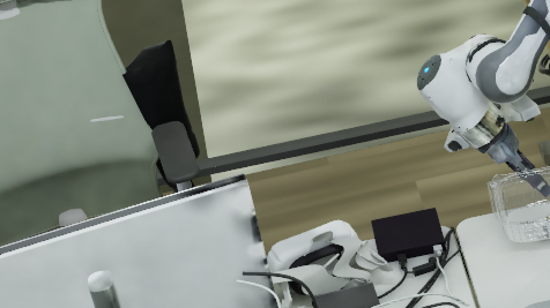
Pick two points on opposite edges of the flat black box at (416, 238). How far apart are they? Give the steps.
True size ~ 13.0 cm
Edge pixels: (376, 246), (442, 233)
Size in pixels = sqrt((442 - 376)**2 + (246 - 233)**2) = 67 px
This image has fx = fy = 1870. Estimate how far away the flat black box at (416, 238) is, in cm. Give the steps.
Distance = focal length * true size / size in pixels = 1870 * 13.0 / 67 = 362.8 cm
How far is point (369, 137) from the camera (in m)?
5.257
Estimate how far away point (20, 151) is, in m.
4.278
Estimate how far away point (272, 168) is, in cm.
523.4
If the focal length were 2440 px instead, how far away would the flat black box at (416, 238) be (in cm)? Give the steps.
Distance = focal length * true size / size in pixels = 2440 * 13.0 / 67 = 473.4 cm
